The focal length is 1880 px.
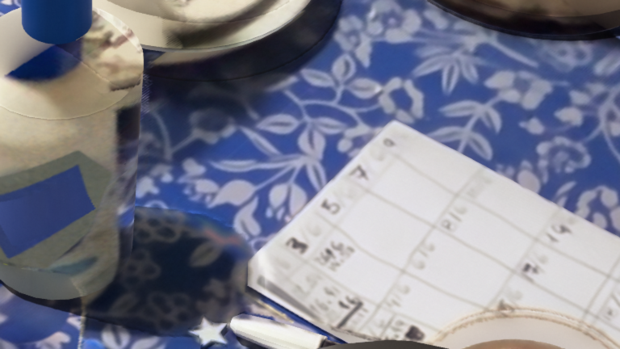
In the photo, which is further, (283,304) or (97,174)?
(283,304)

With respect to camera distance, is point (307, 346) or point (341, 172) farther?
point (341, 172)

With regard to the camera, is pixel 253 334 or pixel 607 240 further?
pixel 607 240

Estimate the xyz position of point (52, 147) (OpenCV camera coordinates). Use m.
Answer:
(-0.087, -0.009, 0.636)

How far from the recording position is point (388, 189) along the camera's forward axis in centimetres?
74.6

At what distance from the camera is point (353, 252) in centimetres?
72.1

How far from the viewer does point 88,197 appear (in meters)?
0.66

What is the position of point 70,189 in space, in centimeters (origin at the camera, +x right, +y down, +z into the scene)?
(-8.3, 0.5, 65.1)

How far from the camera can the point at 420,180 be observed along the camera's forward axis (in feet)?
2.46

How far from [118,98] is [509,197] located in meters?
0.19

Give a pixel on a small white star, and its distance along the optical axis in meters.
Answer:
[212,333], 0.687 meters

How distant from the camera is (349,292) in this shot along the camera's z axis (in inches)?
27.82

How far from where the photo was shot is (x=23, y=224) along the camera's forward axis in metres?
0.67

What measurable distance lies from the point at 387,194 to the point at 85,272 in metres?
0.13

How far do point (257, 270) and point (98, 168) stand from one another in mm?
89

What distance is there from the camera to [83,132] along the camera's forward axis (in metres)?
0.63

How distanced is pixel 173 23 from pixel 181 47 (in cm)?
1.2

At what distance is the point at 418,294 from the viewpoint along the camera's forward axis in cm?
70.7
